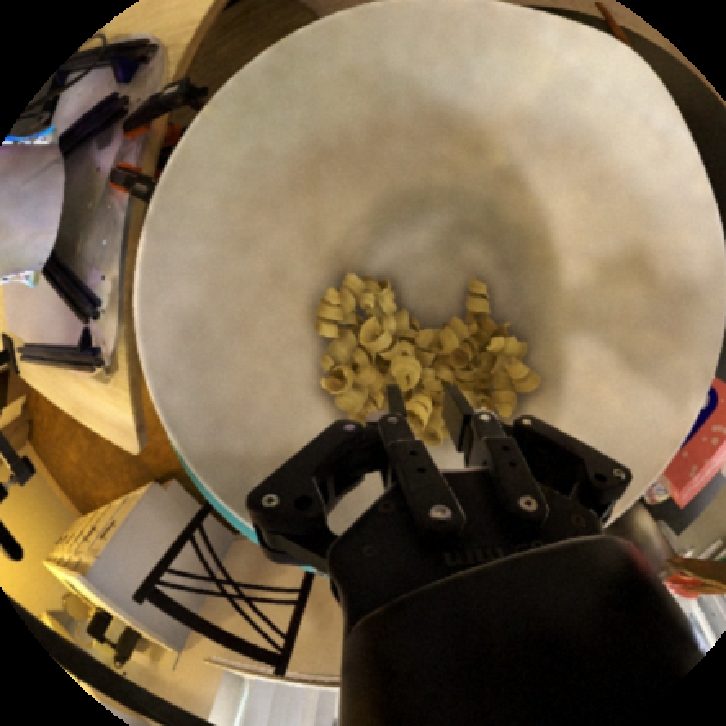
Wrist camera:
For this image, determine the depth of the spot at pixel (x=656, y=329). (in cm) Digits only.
11.5
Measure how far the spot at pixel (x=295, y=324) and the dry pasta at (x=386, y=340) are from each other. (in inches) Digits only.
2.6
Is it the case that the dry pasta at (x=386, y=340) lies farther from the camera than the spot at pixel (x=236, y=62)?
nope
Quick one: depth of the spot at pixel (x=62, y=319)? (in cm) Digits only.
26.6
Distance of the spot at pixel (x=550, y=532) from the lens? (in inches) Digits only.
2.5
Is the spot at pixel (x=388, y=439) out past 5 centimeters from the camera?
yep
